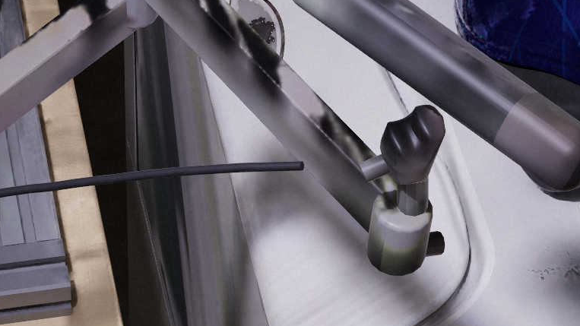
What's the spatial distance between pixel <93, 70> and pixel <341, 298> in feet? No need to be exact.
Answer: Best guess: 4ft.
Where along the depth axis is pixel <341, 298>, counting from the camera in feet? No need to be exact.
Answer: I'd estimate 7ft.
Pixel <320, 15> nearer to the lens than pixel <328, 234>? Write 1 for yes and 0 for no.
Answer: 1
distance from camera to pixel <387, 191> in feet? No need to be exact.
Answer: Roughly 6ft.
